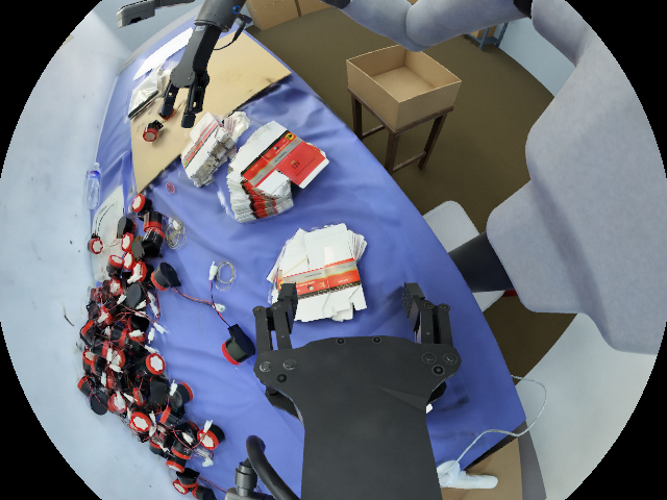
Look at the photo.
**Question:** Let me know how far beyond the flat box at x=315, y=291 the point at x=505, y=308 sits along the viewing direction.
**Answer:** 612 millimeters.

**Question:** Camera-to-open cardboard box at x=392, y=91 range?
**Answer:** 757 millimeters.

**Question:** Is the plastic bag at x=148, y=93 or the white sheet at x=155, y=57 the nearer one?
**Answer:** The plastic bag.

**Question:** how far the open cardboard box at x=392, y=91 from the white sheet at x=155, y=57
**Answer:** 1447 millimeters.

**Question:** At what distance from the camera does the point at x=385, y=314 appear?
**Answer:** 397 millimeters.

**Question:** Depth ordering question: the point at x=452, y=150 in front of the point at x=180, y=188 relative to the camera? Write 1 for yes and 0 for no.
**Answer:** 0

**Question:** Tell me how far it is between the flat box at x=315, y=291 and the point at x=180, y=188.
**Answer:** 451 millimeters.

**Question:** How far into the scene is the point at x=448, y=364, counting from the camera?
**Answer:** 84 millimeters.

